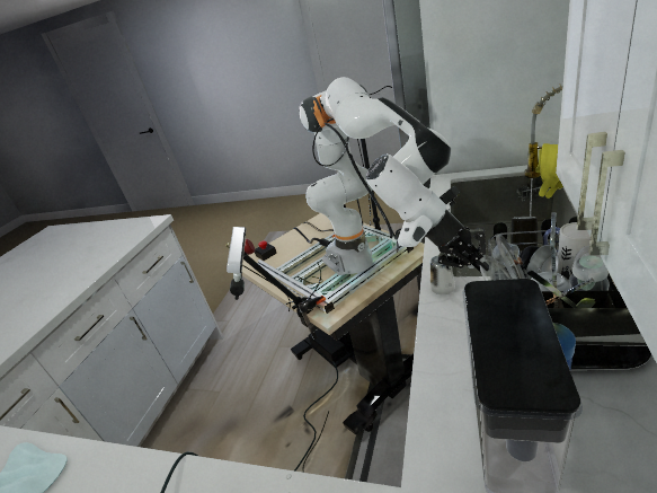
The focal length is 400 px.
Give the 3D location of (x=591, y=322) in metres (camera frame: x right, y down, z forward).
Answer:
(0.520, 0.150, 0.816)

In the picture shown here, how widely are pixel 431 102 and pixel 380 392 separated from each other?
1283 mm

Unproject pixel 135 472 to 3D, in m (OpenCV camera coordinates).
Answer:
(-0.427, 0.500, 0.878)

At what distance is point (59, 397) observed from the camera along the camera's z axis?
1548 millimetres

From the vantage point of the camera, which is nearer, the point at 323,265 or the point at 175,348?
the point at 323,265

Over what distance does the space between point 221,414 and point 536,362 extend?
1888 millimetres

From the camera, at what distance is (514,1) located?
57.49 inches

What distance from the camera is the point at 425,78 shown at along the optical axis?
1700mm

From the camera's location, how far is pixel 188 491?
32.13 inches

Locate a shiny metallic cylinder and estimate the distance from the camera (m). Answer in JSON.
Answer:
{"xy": [440, 279], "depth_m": 1.140}

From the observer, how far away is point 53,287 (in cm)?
173.8

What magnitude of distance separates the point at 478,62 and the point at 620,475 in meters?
1.418

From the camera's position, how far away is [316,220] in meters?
2.139

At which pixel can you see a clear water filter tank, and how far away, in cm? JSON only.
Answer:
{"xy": [532, 467], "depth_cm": 62.3}

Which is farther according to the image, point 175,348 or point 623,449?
point 175,348

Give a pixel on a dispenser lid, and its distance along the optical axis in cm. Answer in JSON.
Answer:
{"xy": [518, 327], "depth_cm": 66.6}

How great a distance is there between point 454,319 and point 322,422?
115.6 cm

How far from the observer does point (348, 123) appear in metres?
1.043

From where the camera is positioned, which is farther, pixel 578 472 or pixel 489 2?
pixel 489 2

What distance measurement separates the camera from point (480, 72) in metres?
1.605
